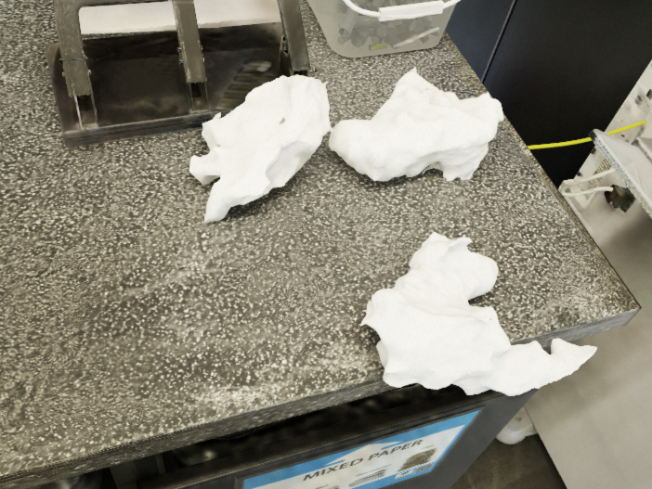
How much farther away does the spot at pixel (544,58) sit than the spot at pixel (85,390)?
by 0.757m
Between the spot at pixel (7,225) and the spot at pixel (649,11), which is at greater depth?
My answer is the spot at pixel (649,11).
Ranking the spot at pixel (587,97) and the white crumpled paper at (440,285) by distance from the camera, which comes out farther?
The spot at pixel (587,97) is the more distant one.
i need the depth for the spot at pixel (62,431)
Maybe 0.460m.
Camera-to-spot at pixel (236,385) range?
The spot at pixel (236,385) sits about 0.498m away.
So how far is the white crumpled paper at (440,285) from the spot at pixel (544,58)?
My estimate is 0.883m.
